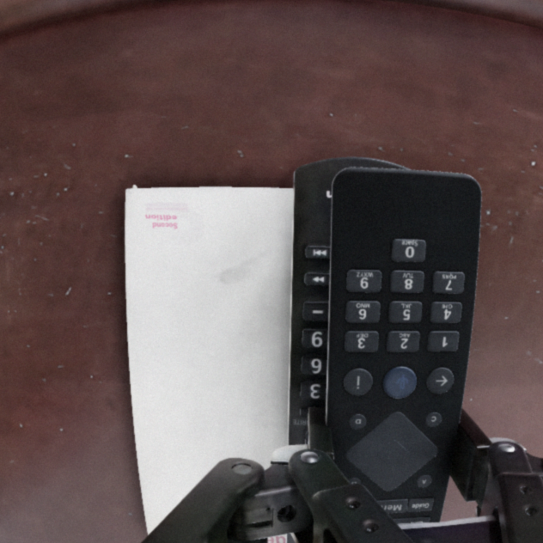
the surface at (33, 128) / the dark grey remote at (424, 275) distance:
0.20 m.
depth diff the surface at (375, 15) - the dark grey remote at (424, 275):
0.05 m.
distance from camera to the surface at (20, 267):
0.20 m.
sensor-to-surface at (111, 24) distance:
0.19 m.
